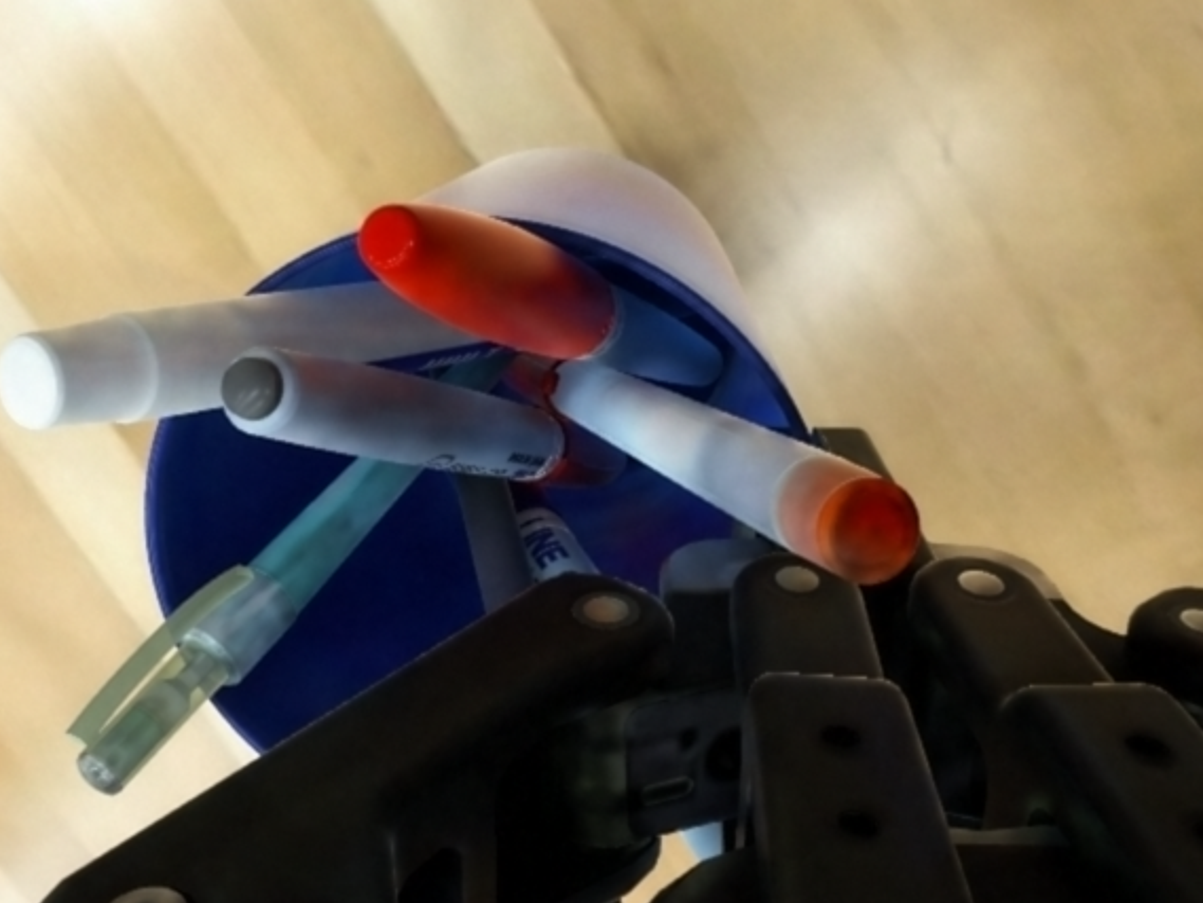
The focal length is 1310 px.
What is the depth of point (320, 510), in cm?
16.7
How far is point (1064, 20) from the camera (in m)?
0.244
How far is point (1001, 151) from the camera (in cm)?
25.3
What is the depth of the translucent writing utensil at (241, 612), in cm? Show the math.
Physical span ≈ 1.1 cm
Edge pixels: (210, 581), (272, 643)
Span in pixels = √((272 - 210)² + (643 - 581)²) = 88 px
Depth = focal length × physical span / span in pixels = 1310 × 1.1 / 88 = 16.4 cm
